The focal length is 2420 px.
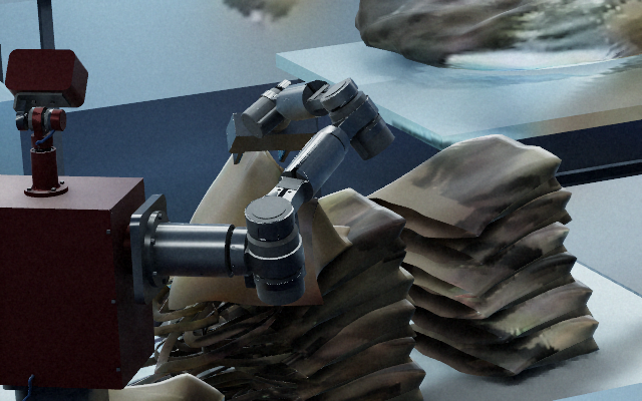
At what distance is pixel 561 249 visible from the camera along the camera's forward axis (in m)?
4.59

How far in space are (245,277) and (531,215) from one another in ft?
3.29

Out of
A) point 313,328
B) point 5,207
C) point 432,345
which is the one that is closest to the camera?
point 5,207

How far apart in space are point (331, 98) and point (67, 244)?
484 millimetres

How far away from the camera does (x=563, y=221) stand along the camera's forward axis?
15.143 feet

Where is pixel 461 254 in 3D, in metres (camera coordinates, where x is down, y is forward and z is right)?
(0.101, 4.577, 0.266)

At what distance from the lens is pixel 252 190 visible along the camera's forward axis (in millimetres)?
4290

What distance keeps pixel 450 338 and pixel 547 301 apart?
0.631ft

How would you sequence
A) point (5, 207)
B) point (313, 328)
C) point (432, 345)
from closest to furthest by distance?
point (5, 207)
point (313, 328)
point (432, 345)

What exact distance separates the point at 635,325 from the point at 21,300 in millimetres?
1469

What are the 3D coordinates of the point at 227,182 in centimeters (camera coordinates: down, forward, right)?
(-3.2, 439.6, -17.0)

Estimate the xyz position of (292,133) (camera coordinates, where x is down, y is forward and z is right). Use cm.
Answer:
(-11.6, 420.0, -5.0)

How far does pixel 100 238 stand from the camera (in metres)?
3.64

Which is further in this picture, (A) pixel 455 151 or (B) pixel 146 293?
(A) pixel 455 151

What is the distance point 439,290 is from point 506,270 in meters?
0.13

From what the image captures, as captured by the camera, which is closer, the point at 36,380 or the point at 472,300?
the point at 36,380

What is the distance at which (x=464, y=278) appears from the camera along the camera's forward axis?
4498mm

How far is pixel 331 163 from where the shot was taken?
373.1cm

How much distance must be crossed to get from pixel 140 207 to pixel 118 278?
11.4cm

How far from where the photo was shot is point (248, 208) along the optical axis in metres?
3.64

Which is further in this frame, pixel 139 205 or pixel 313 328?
pixel 313 328

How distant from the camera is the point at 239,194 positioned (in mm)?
4306

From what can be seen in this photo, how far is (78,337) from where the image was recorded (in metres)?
3.69
